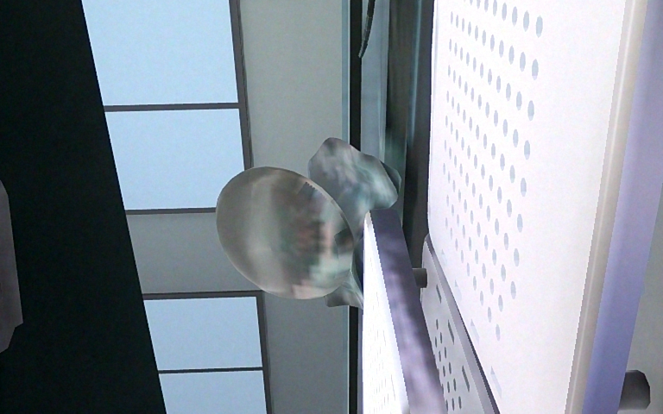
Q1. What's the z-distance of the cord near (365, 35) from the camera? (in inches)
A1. 30.1

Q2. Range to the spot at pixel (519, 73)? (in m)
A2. 0.111

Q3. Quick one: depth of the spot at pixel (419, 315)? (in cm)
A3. 15.9

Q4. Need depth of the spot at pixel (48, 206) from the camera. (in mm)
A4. 1182

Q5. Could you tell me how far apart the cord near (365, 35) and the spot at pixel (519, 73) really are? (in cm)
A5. 67.6

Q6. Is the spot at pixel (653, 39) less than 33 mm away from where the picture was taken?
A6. No

